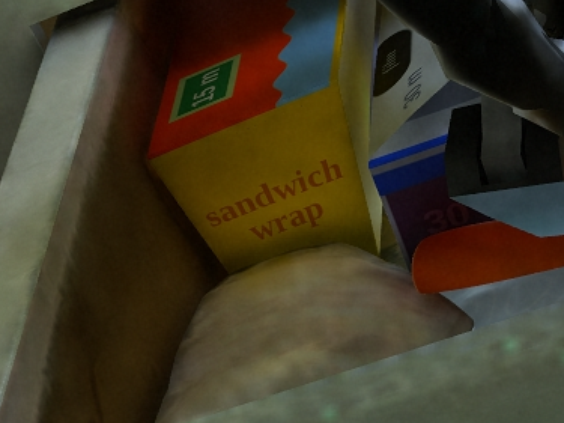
In this image, the depth of pixel [274, 351] is roughly 22.6 inches.
Measured in 3D, the distance from pixel [23, 247] to pixel [451, 124] is 5.0 inches.
Of pixel [485, 243] and pixel [548, 92], the camera is farther from pixel [485, 243].
The vector from pixel [330, 60] to pixel [548, 92] has a length of 14.6 inches.
The distance between the camera and pixel [33, 244] comes out to 21.9 inches.
Looking through the camera, pixel [330, 60] is about 24.8 inches away.
The straight-line distance between pixel [33, 244] and pixel [485, 243] is 4.7 inches.
